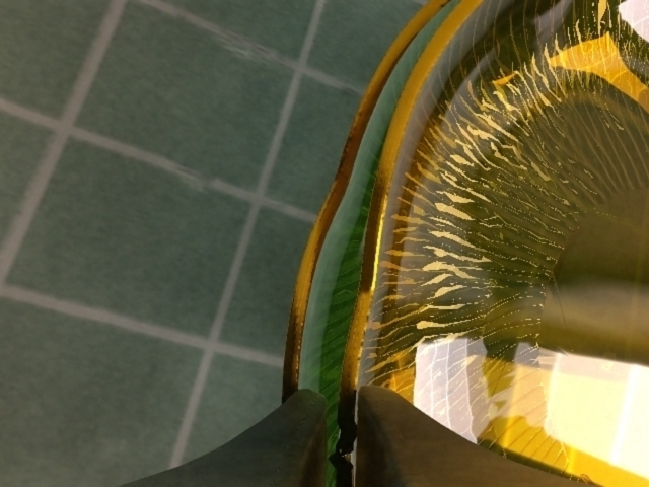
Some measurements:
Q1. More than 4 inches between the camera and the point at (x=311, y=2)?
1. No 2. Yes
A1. 2. Yes

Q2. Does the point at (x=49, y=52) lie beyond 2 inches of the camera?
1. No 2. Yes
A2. 2. Yes

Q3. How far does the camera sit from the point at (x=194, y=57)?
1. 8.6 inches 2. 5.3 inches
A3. 2. 5.3 inches

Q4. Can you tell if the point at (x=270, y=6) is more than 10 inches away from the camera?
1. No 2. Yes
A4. 1. No

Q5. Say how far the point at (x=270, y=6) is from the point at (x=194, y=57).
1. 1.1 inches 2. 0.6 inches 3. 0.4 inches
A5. 1. 1.1 inches

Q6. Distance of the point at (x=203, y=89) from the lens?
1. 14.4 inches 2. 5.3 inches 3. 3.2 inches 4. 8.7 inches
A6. 2. 5.3 inches

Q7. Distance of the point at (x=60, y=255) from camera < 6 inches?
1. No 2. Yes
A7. 2. Yes

